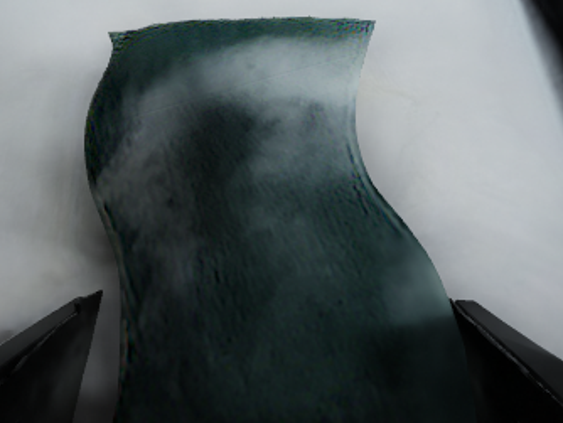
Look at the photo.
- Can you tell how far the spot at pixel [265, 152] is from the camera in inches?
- The spot at pixel [265, 152] sits about 3.8 inches away.
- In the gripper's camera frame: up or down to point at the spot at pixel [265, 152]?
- Up, in the image.
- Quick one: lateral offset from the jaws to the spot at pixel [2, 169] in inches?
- Approximately 2.6 inches left.
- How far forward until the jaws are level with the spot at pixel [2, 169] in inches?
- Approximately 0.7 inches.
